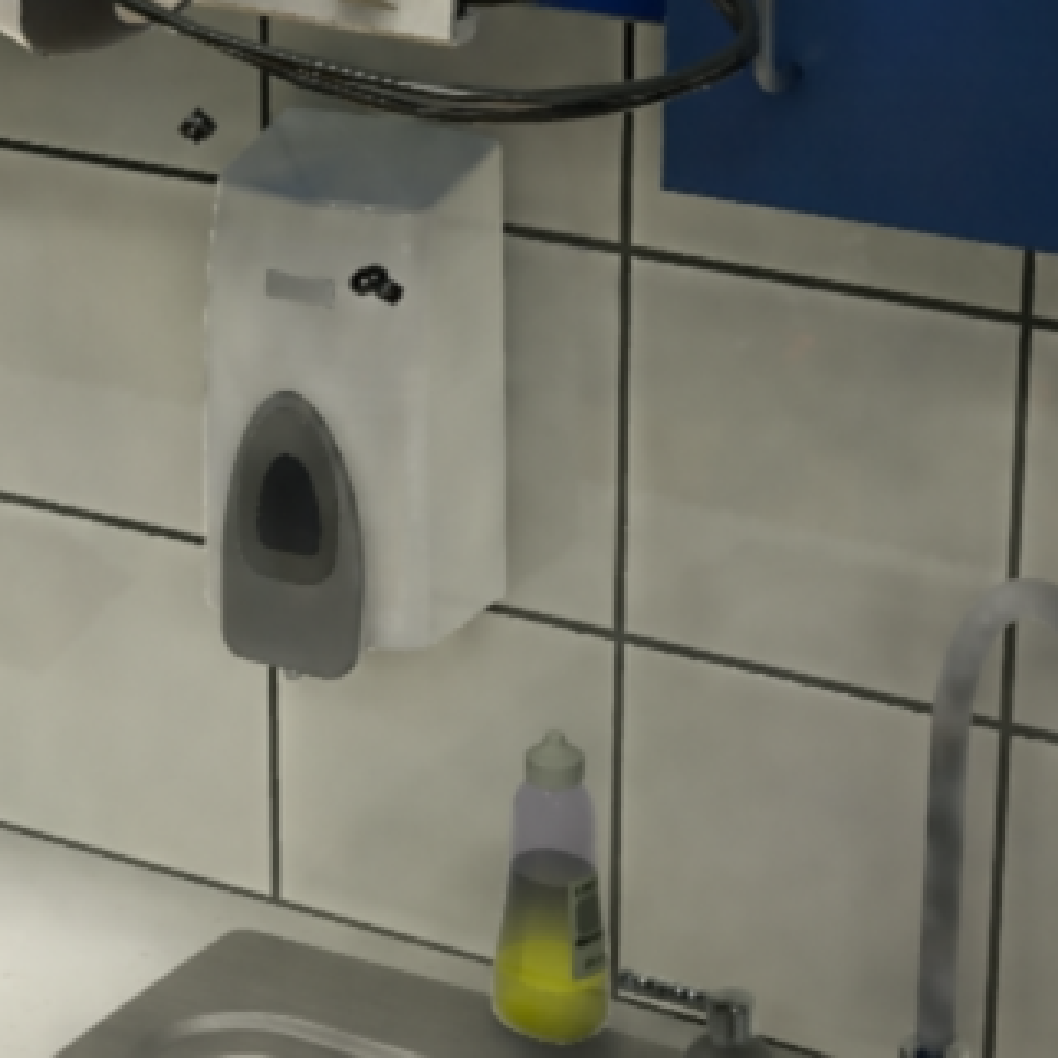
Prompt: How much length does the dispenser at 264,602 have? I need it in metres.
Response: I'd say 0.15 m.

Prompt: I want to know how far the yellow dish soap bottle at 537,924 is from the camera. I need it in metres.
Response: Roughly 2.04 m from the viewpoint.

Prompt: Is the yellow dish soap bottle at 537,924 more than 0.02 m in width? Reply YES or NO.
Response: YES

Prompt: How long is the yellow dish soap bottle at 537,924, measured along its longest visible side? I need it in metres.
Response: I'd guess 0.13 m.

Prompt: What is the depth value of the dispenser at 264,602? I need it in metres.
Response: That's 2.02 m.

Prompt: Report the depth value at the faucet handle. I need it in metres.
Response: Depth: 1.95 m.

